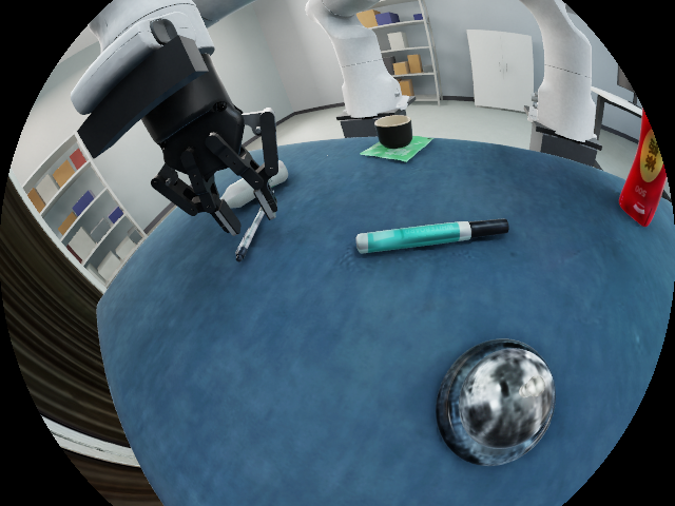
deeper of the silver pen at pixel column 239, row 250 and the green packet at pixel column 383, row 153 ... green packet
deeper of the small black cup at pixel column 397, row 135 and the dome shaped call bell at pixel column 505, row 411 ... small black cup
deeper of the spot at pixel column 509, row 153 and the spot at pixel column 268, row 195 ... spot at pixel column 509, row 153
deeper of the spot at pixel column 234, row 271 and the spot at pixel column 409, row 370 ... spot at pixel column 234, row 271
